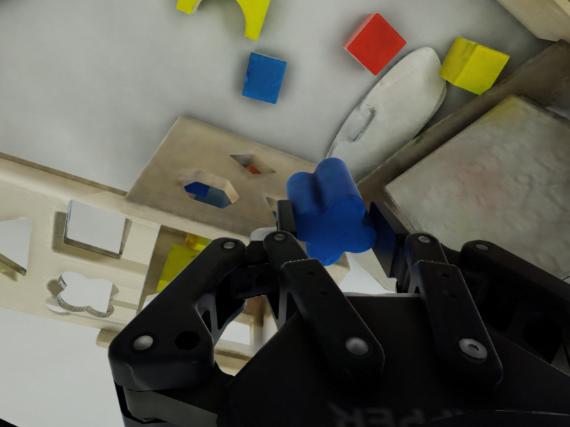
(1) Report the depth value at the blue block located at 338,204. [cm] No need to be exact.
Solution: The depth is 15 cm.
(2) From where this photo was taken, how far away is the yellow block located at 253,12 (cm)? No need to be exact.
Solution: I'd estimate 22 cm.
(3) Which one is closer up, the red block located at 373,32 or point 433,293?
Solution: Closer: point 433,293
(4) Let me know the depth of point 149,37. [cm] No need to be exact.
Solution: It's roughly 25 cm from the lens.
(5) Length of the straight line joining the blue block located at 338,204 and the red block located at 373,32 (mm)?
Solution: That's roughly 152 mm.
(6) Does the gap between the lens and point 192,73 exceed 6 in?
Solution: yes
